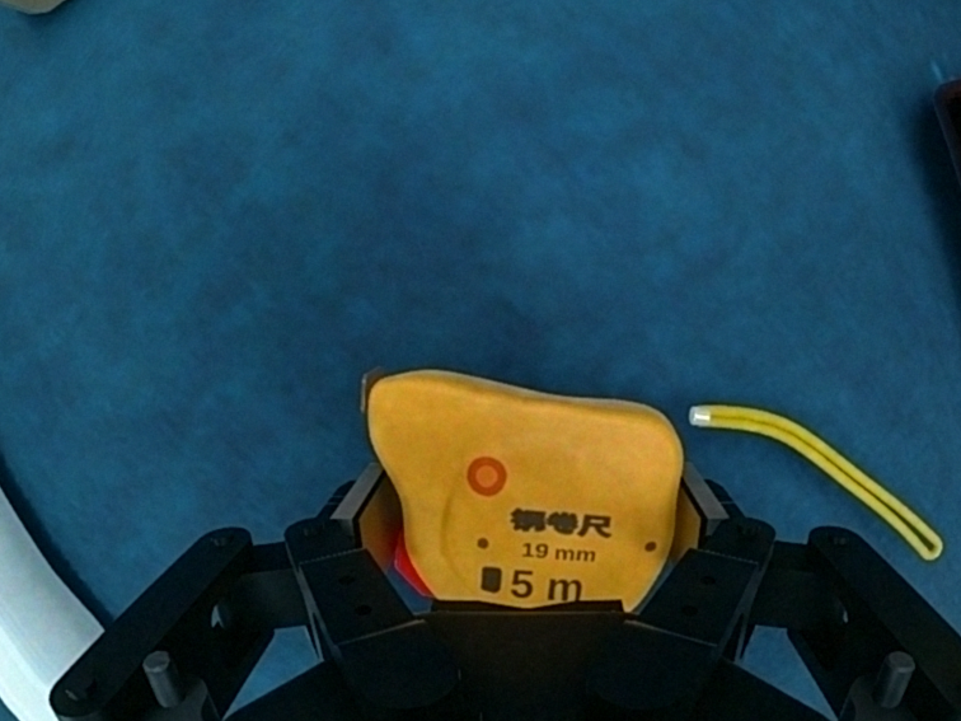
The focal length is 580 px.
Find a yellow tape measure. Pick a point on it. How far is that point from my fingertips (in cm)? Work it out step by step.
Where the fingertips would meet: at (530, 495), depth ≈ 15.6 cm
Yellow tape measure: at (570, 508), depth ≈ 13.1 cm
Ahead = object depth − fingertip depth = 13.1 − 15.6 = -2.5 cm
Right of the fingertips ≈ 0.9 cm
Down from the fingertips ≈ 0.0 cm
Distance = √(ahead² + right² + down²) = √((-2.5)² + 0.9² + 0.0²) = 2.7 cm
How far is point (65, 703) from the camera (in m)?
0.054
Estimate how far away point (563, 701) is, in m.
0.067
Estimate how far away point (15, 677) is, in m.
0.148
